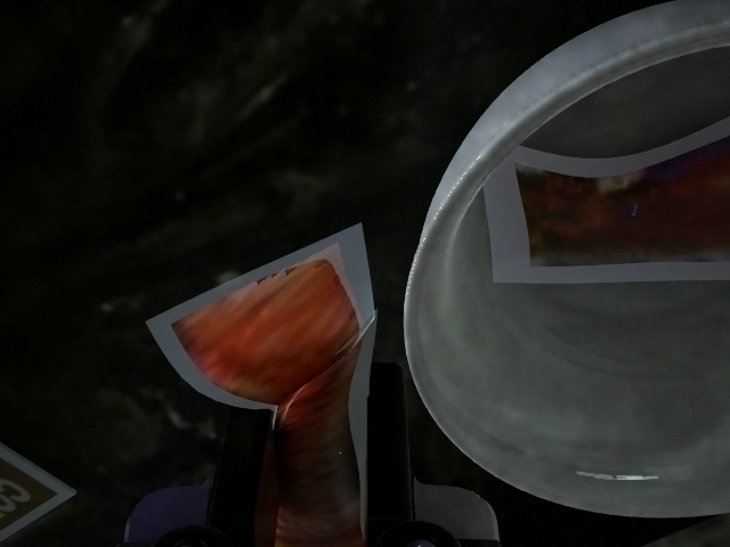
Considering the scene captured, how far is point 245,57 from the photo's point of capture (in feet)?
0.596

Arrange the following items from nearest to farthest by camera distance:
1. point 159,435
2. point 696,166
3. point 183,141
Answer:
1. point 696,166
2. point 183,141
3. point 159,435

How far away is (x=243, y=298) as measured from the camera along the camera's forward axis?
0.420ft

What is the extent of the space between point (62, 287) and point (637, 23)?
0.159 meters

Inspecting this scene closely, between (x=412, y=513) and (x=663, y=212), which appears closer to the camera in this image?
(x=412, y=513)

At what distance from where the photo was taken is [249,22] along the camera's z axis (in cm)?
17.7

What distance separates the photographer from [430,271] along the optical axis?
153 mm

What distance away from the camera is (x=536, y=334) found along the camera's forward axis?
208 millimetres

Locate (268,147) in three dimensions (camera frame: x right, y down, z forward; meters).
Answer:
(-0.023, -0.030, 0.195)

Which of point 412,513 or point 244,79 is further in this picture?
point 244,79

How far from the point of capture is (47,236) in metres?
0.212

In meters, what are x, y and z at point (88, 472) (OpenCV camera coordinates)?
(-0.089, 0.064, 0.267)

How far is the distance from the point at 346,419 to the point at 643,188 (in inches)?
3.35

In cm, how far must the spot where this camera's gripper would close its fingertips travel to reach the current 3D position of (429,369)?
2.7

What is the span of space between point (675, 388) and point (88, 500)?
18.9 centimetres

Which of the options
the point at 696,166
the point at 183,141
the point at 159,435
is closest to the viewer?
the point at 696,166

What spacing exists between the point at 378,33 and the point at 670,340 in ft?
0.352

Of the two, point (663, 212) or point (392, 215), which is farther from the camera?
point (392, 215)

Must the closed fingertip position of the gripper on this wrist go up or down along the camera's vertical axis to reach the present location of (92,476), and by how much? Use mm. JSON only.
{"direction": "down", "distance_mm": 42}

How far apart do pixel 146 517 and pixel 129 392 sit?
0.132 metres

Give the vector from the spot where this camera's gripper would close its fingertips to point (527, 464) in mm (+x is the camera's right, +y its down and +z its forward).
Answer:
(45, 19, 36)

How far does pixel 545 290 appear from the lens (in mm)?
208

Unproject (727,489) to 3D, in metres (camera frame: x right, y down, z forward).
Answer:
(0.083, 0.049, 0.189)

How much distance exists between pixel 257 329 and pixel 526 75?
0.222 ft

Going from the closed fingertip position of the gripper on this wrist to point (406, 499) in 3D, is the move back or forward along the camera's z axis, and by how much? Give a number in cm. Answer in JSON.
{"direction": "back", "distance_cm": 3.3}

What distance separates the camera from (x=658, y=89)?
17.6cm

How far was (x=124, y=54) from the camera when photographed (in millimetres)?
182
